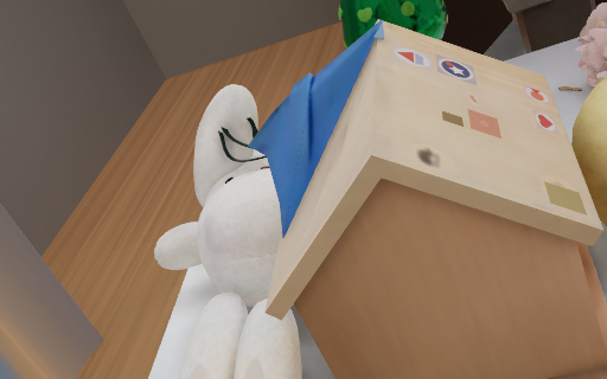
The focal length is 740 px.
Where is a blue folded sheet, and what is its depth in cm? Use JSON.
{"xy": [305, 123], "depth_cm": 60.6}
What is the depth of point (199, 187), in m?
0.877
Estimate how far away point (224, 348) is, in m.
0.676
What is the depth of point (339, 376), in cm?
59.7
